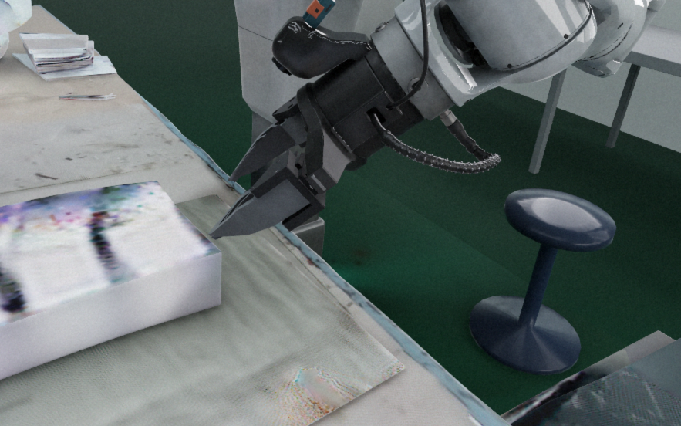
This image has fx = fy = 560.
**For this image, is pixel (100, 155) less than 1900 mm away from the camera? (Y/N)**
Y.

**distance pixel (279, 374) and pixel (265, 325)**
~75 mm.

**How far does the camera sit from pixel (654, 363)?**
~808 mm.

